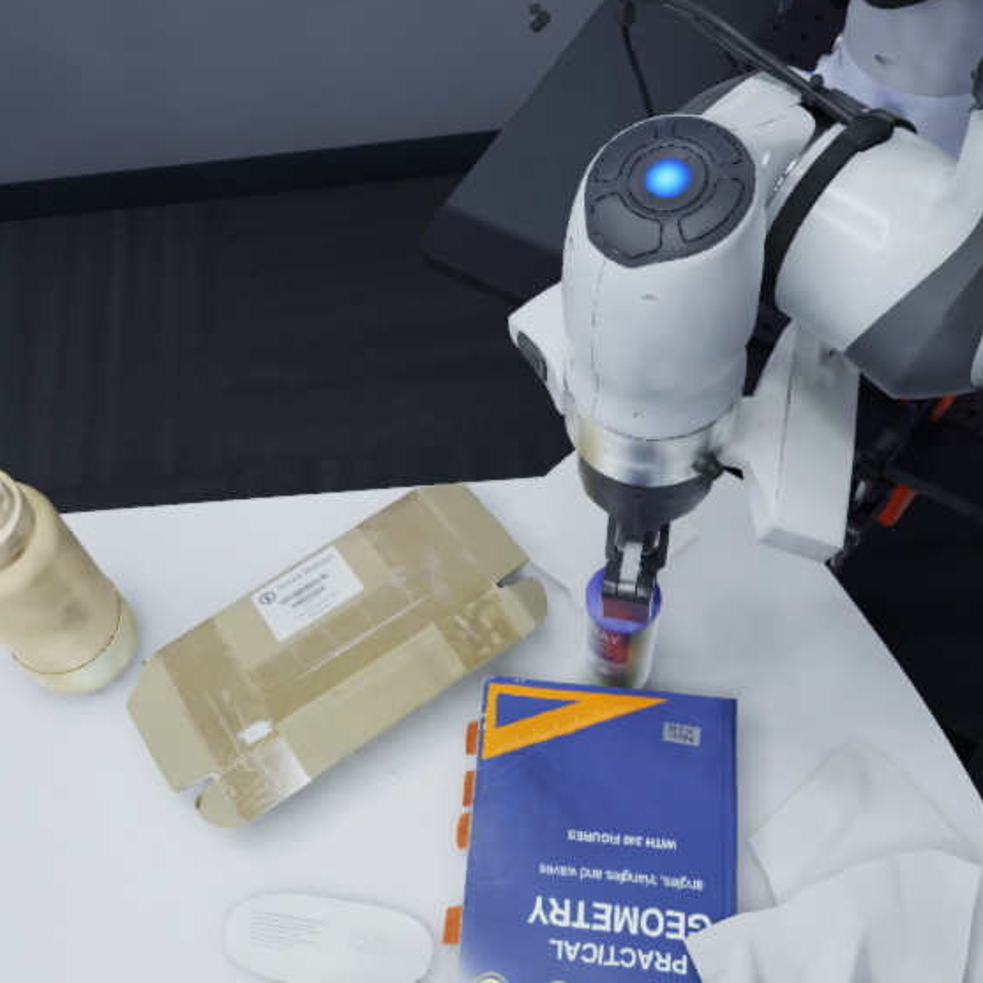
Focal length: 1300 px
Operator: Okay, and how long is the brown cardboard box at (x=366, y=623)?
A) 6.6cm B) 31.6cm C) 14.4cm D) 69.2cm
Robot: B
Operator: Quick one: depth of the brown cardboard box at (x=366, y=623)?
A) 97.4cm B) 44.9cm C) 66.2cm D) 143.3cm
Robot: A
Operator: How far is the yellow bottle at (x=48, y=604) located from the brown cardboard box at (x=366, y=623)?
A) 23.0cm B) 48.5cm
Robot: A
